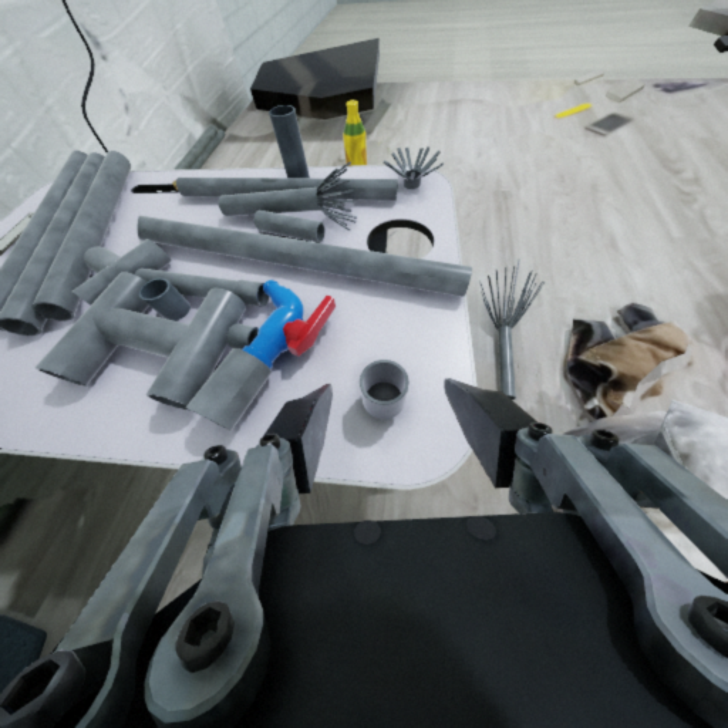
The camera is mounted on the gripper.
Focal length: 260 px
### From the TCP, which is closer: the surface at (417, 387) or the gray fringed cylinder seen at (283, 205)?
the surface at (417, 387)

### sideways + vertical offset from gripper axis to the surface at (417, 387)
0.029 metres right / 0.029 metres down

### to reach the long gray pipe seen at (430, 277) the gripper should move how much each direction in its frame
0.044 metres right / 0.053 metres up / 0.119 metres forward

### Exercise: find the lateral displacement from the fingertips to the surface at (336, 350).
0.038 metres left

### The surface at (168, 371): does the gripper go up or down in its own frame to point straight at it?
down

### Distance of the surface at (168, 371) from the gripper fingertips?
~0.163 metres

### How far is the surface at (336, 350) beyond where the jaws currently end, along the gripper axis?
~0.093 metres

